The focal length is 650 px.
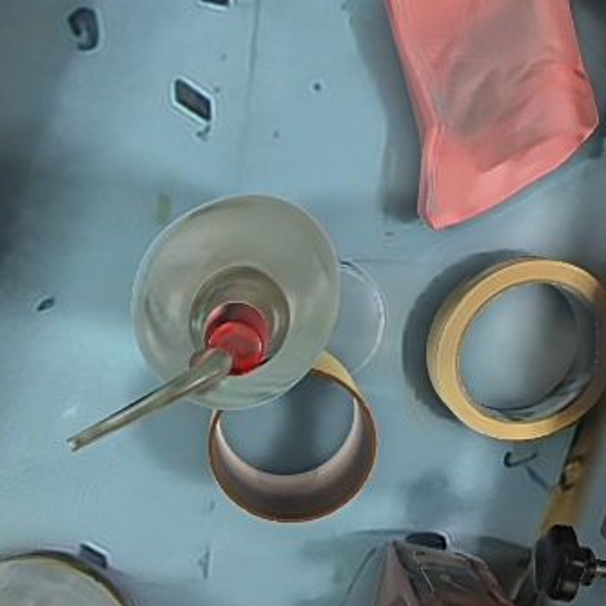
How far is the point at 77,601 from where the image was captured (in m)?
0.357

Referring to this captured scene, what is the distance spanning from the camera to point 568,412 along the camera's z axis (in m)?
0.381

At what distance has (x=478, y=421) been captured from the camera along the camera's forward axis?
377 mm

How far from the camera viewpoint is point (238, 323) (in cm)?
17.9

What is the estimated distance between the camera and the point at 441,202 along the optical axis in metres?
0.352

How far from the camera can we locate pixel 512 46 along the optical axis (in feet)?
1.086

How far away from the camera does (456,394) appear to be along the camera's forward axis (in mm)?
374

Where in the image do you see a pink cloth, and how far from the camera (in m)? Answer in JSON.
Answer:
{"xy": [527, 66], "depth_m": 0.332}

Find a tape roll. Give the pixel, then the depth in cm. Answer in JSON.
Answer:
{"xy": [349, 463], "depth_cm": 36.9}
